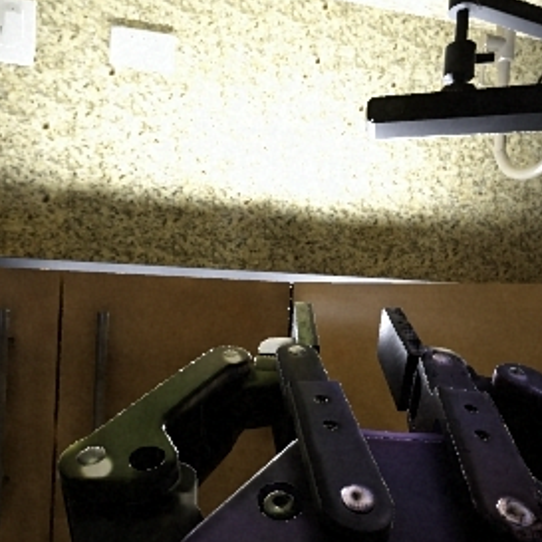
Q1. Between the spot at 340,120 and the spot at 259,475, how far is it in centimeters?
A1. 91.3

Q2. Can you tell how far the spot at 340,120 is from the camera in centimeters?
A2. 91.6

Q3. I'd like the distance from the camera to the spot at 46,445. Give it in centimeters.
A3. 48.4

Q4. how far is it the spot at 42,237 to the spot at 46,445
Give it in centimeters.
A4. 41.8

